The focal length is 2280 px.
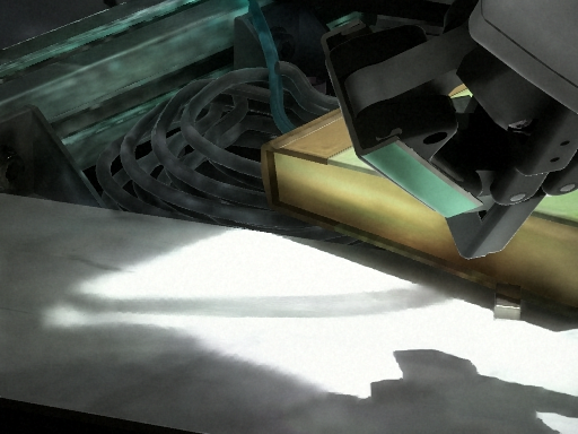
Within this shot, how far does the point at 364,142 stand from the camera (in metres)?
0.51

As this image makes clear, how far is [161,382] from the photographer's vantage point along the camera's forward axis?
0.57m

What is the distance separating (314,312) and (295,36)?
28.4 centimetres

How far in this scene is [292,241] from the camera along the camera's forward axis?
73.1 cm

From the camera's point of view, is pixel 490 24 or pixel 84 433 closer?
pixel 490 24

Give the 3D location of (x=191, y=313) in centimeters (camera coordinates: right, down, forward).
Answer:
(-2.7, 2.7, 64.0)

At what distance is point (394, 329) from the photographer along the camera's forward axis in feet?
2.10

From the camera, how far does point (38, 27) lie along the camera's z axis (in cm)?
101.1

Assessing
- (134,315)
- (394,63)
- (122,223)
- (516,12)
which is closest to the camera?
(516,12)

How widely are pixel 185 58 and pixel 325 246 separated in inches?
6.57

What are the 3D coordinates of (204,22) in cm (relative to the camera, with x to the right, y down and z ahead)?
(-3.2, -7.5, 87.3)

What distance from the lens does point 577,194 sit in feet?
2.18

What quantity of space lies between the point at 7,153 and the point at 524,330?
223mm

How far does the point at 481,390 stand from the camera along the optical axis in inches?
23.16

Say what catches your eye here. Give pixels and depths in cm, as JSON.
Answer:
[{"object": "small rod", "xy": [509, 301], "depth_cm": 66.2}]

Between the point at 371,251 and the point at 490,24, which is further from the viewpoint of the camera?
the point at 371,251

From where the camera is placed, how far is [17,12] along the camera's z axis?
40.46 inches

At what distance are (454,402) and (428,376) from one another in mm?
22
